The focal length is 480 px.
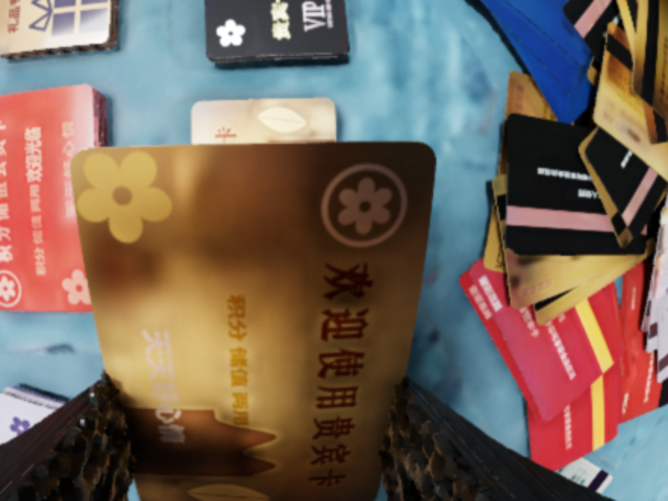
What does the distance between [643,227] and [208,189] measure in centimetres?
21.2

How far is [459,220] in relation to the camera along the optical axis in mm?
197

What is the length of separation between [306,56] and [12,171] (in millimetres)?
122

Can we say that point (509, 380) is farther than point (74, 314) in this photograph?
Yes

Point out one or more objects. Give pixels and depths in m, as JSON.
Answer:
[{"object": "gold plastic card", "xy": [302, 342], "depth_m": 0.081}, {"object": "heaped card", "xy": [574, 336], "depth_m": 0.202}]

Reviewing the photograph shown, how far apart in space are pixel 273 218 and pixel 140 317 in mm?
28

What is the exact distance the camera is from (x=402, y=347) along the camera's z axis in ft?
0.279

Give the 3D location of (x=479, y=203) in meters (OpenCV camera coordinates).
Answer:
(0.061, -0.018, 0.198)

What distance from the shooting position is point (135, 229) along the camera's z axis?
0.067 m

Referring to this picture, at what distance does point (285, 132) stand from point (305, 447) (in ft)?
0.389

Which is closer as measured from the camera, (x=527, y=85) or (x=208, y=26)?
(x=208, y=26)

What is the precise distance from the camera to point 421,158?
70 mm

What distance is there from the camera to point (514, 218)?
0.183m

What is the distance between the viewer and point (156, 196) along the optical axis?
2.57 inches

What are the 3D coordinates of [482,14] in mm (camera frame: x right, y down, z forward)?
(69, -100, 188)

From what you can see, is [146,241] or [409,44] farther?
[409,44]

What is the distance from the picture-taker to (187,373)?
8.0 centimetres

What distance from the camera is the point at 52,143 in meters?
0.154
